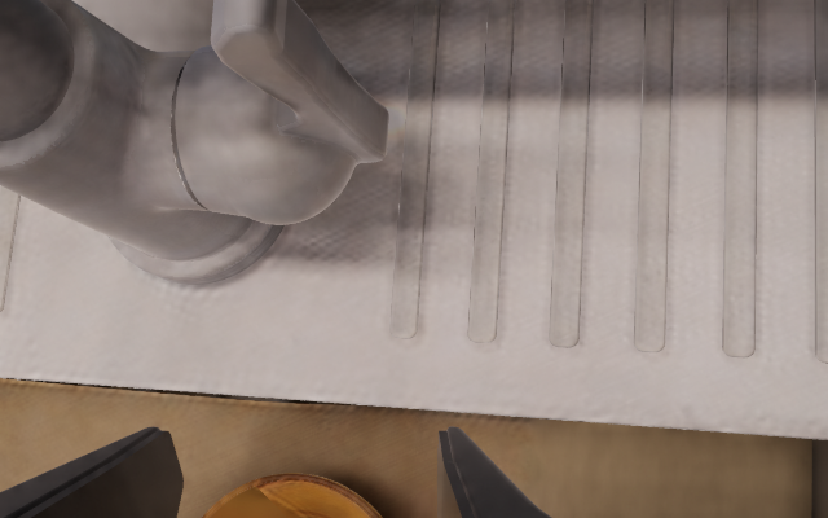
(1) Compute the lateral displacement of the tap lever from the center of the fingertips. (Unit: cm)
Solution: 1.3 left
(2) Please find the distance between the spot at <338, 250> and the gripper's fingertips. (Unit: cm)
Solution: 10.2
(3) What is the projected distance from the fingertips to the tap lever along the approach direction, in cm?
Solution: 6.7
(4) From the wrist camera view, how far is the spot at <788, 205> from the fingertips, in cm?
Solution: 12.7
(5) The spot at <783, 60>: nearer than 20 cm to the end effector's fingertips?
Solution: Yep
